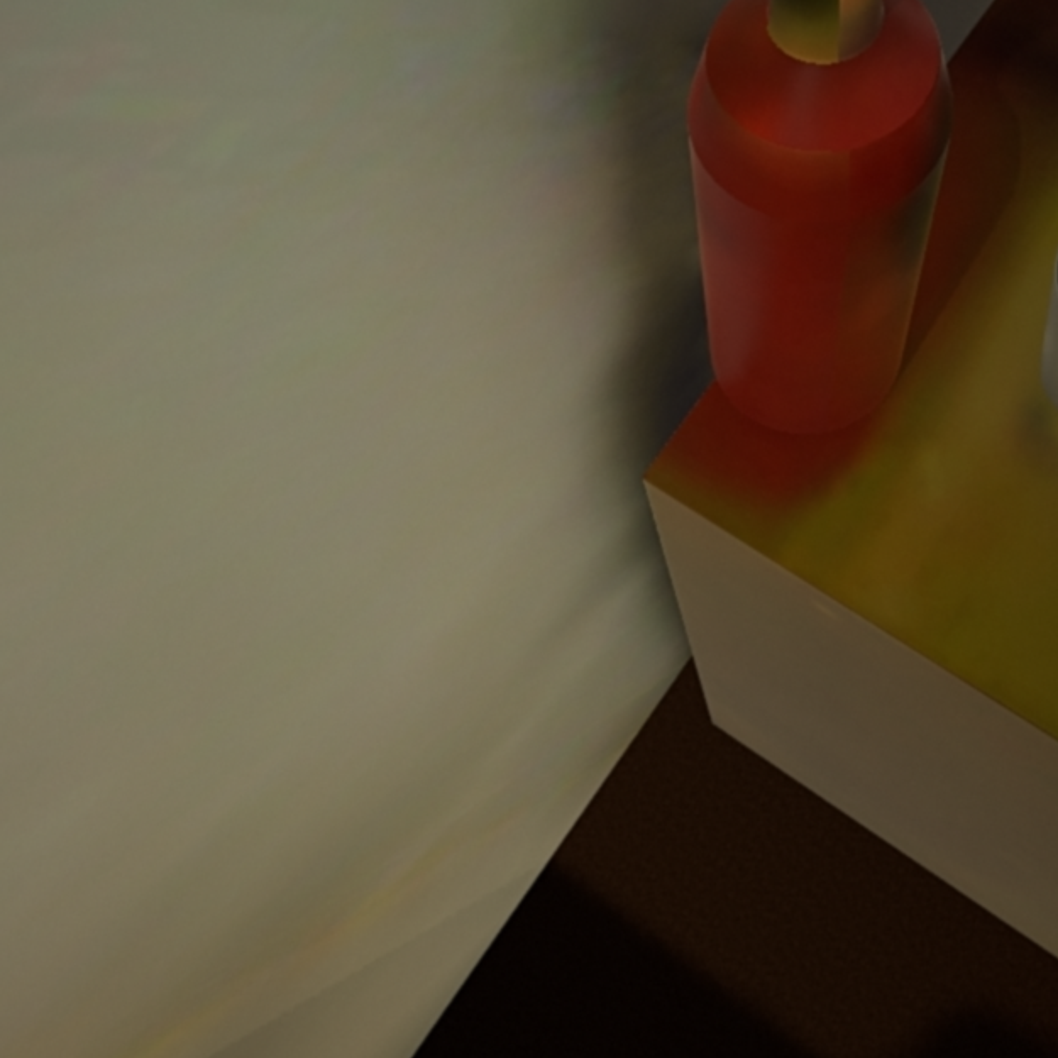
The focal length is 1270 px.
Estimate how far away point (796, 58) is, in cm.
34.8
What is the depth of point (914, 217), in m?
0.398
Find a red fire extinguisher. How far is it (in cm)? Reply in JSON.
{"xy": [843, 109], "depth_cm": 35.2}
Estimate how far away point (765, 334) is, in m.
0.454
